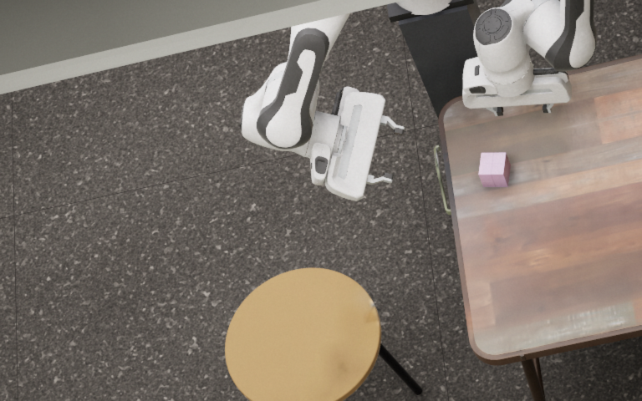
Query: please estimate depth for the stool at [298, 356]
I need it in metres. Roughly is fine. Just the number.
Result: 4.9
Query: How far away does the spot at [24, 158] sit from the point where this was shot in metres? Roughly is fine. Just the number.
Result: 5.8
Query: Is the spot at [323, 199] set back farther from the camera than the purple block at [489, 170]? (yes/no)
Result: Yes
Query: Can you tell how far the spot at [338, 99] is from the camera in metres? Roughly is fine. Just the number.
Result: 4.4
